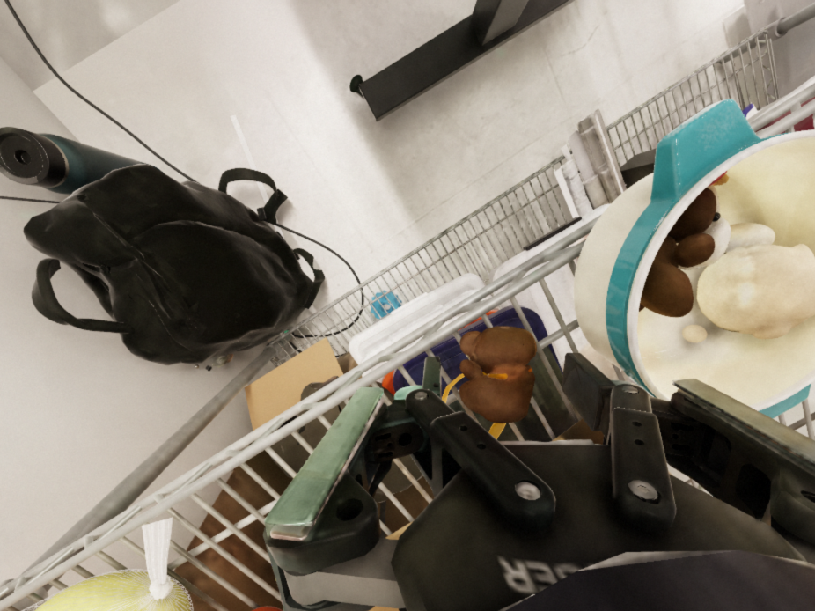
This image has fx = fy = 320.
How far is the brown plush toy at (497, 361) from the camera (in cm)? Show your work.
Physical size ≈ 5.2 cm
Endpoints: (481, 415), (509, 326)
Apparent size = √((509 − 481)² + (415 − 326)²) = 93 px
Depth = focal length × physical size ÷ apparent size = 320 × 5.2 ÷ 93 = 17.9 cm
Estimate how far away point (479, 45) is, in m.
0.673
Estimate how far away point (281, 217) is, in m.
0.818
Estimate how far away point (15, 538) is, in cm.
31.6
